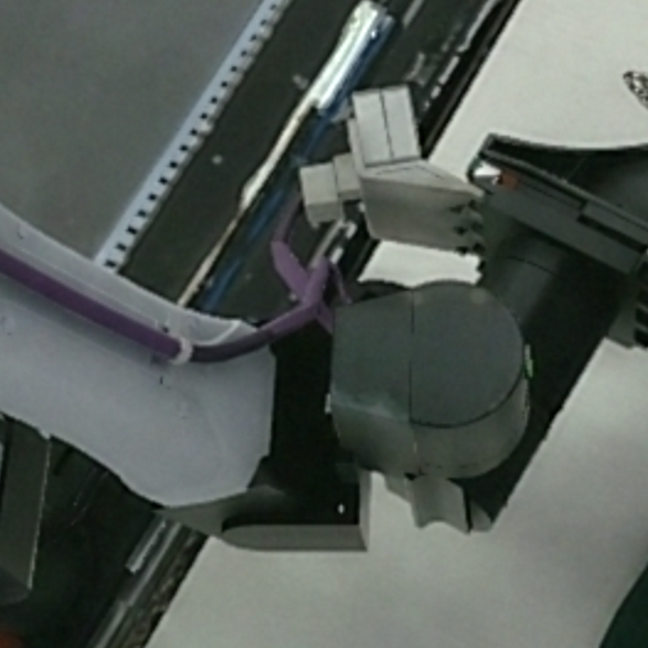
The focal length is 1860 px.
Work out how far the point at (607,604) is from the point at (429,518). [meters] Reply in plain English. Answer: Straight-line distance, the point at (607,604) to the point at (429,518): 0.156 m.
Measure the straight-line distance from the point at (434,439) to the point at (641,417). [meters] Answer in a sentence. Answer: The direct distance between the point at (434,439) and the point at (641,417) works out to 0.259 m.
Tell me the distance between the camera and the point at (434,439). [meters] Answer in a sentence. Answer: Seen from the camera, the point at (434,439) lies at a depth of 0.653 m.
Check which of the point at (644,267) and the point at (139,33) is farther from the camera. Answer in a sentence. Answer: Of the point at (644,267) and the point at (139,33), the one sitting further away is the point at (139,33).
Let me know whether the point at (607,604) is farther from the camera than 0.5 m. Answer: Yes.
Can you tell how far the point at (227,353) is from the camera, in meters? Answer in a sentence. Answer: The distance between the camera and the point at (227,353) comes out to 0.676 m.
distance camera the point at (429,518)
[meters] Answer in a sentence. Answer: The camera depth at the point at (429,518) is 0.737 m.
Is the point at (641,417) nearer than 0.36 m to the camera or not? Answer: No.
